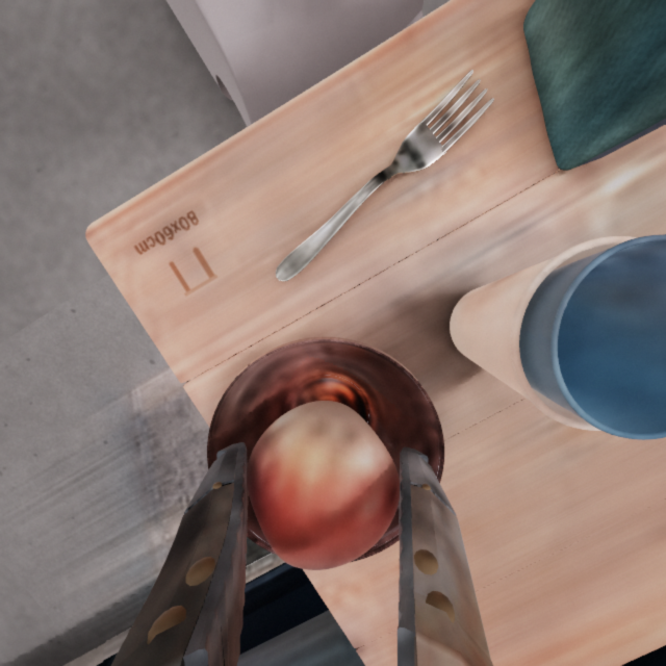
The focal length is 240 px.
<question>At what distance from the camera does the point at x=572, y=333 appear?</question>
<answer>Its depth is about 15.5 cm.</answer>
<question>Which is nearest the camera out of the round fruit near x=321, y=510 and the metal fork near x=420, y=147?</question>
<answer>Looks like the round fruit.</answer>
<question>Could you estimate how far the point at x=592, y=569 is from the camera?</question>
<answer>Close to 22.4 cm.</answer>
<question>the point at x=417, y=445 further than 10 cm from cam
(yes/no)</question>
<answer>yes</answer>
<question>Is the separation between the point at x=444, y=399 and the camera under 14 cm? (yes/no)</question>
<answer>no</answer>
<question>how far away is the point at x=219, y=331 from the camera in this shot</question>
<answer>It's 19.9 cm away.</answer>
